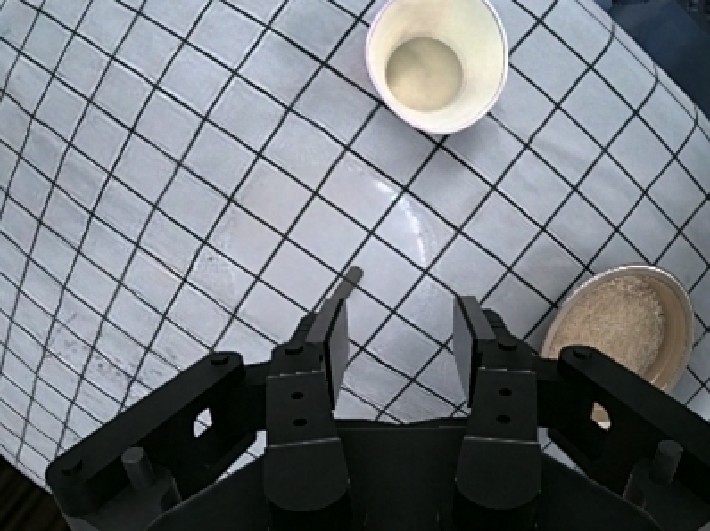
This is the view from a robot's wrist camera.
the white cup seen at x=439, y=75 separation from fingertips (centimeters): 20.1
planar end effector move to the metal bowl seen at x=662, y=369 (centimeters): right: 21.5, down: 10.1
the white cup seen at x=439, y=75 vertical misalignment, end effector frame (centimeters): up: 10.4
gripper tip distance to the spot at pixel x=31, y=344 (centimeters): 40.5
